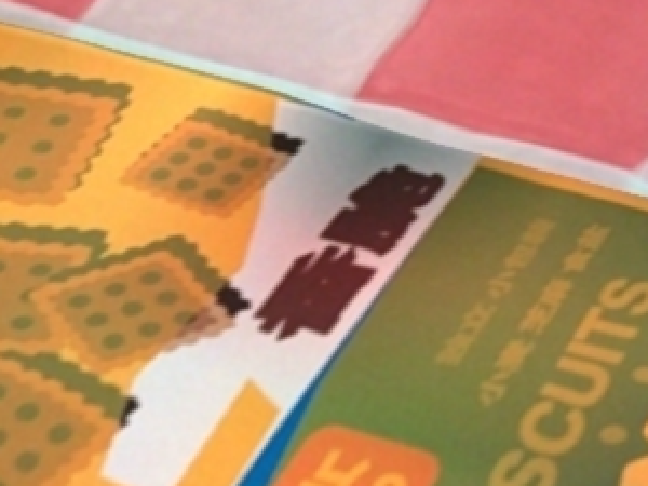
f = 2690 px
(1) How far does the surface at [392, 398] lie from the point of view of this shot?
Solution: 27.8 cm
(2) Which of these is closer to the viewer: the surface at [521, 201] or the surface at [361, 113]?
Solution: The surface at [521, 201]
(3) Estimate depth: the surface at [541, 225].
Solution: 29.8 cm
(4) The surface at [623, 271] and the surface at [461, 100]: how much farther off is the second one?
Solution: 6.1 cm
(5) Depth reading at the surface at [368, 247]?
Solution: 29.6 cm
